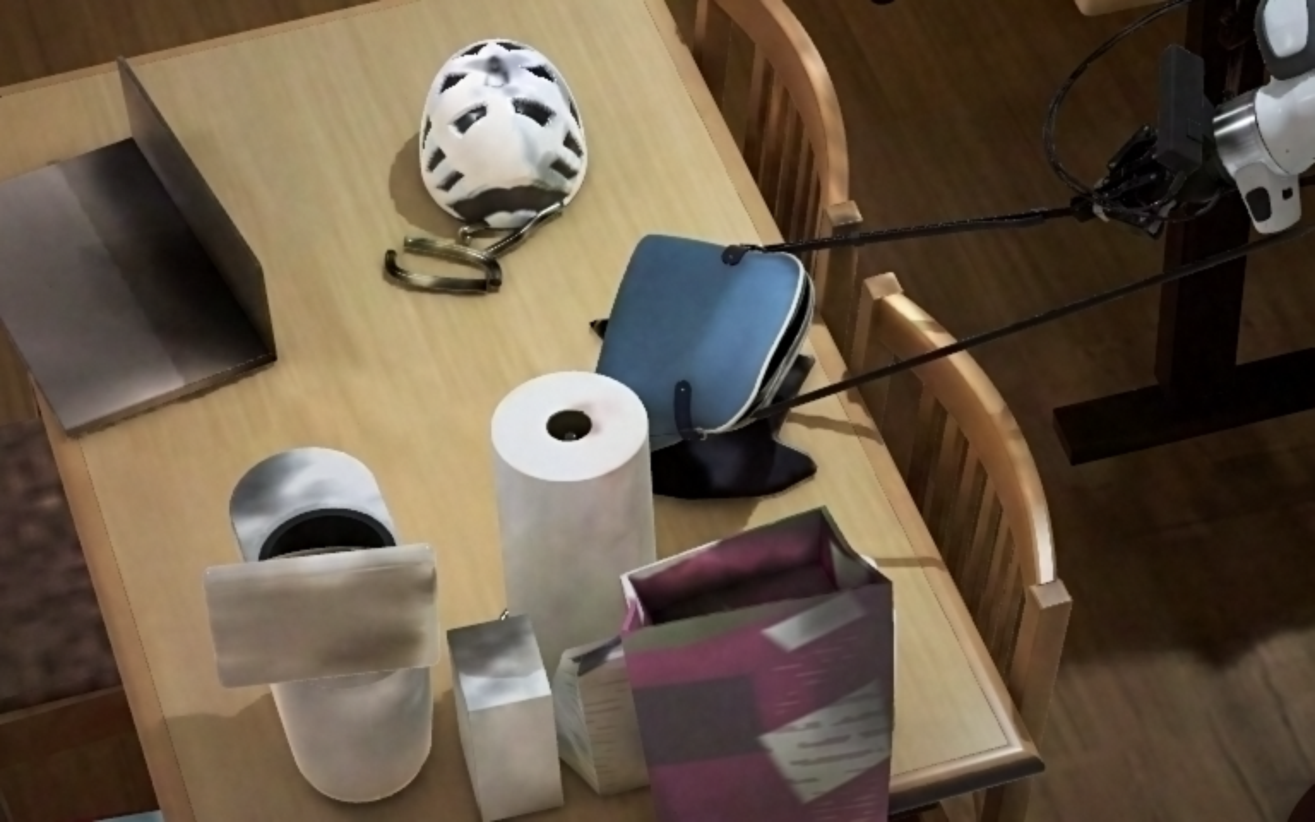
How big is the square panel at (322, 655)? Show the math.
True size ≈ 32.0 cm
Opposite edges: (314, 447), (329, 796)
Size in the image = √((329 - 314)² + (796 - 447)²) = 349 px
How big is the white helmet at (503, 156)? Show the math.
True size ≈ 20.6 cm
Opposite edges: (503, 39), (503, 231)
Size in the image = 231 - 39 = 192 px
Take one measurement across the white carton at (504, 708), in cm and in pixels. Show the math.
True size ≈ 18.4 cm
Opposite edges: (486, 621), (526, 813)
Size in the image = √((526 - 486)² + (813 - 621)²) = 196 px
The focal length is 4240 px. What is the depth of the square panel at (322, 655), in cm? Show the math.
Depth = focal length × true size / size in the image = 4240 × 32.0 / 349 = 388.8 cm
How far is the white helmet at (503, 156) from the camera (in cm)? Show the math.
Depth = focal length × true size / size in the image = 4240 × 20.6 / 192 = 454.9 cm
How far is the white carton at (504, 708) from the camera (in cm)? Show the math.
Depth = focal length × true size / size in the image = 4240 × 18.4 / 196 = 398.0 cm
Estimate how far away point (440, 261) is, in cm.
440.7
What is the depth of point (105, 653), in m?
4.458
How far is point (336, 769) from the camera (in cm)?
383.7
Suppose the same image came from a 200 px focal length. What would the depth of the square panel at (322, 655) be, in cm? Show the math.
Depth = focal length × true size / size in the image = 200 × 32.0 / 349 = 18.3 cm
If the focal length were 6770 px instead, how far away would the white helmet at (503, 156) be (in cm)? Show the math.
Depth = focal length × true size / size in the image = 6770 × 20.6 / 192 = 726.4 cm
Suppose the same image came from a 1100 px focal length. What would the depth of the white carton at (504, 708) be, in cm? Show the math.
Depth = focal length × true size / size in the image = 1100 × 18.4 / 196 = 103.3 cm
